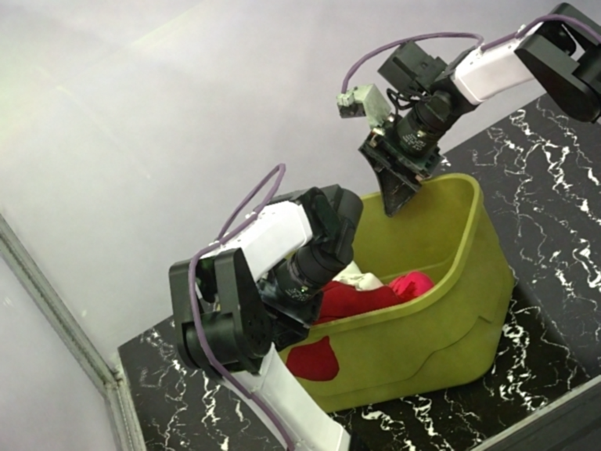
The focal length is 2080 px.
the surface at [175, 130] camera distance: 10.3 ft.
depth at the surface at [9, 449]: 8.3 ft.
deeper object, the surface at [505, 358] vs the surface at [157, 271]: The surface at [157, 271].
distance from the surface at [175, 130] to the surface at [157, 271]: 0.8 ft.
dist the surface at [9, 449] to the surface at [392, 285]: 2.0 ft.
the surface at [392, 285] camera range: 9.3 ft.
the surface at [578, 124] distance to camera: 10.2 ft.
